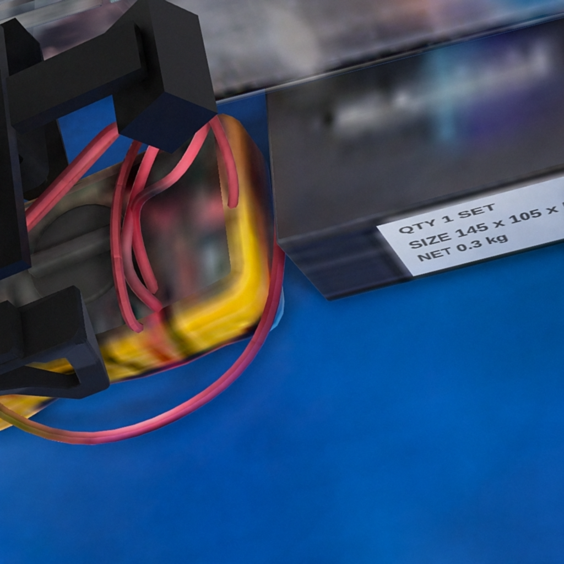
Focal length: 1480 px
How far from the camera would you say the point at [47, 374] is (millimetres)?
546 mm

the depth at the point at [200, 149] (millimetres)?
568 mm

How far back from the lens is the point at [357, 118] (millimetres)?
535 mm

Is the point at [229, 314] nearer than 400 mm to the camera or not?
no

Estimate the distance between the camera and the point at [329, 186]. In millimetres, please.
527 mm

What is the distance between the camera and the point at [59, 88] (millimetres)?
476 mm

